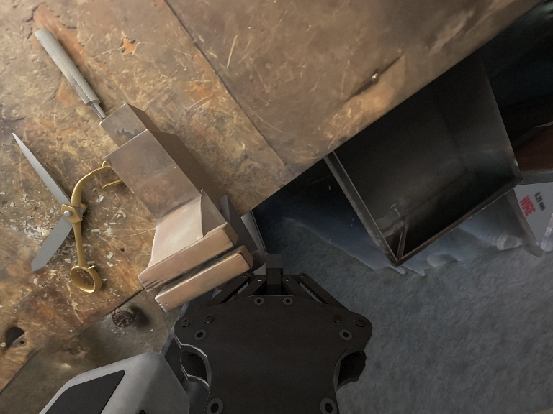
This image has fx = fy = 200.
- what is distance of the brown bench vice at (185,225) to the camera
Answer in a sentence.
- Its depth is about 24.3 cm.
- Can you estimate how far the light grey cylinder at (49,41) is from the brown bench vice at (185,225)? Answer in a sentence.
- They're about 30.1 cm apart.
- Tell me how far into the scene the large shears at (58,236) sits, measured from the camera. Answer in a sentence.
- The large shears at (58,236) sit about 33.5 cm away.
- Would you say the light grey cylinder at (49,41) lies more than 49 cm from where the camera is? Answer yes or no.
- no
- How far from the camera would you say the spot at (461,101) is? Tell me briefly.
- Estimated at 43.8 cm.
